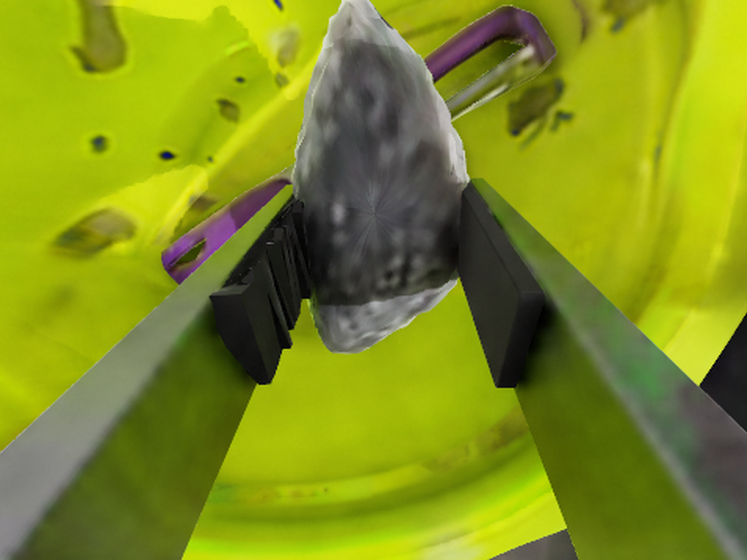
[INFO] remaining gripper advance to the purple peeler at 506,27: 5.9cm
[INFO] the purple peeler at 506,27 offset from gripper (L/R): 4.0cm to the right
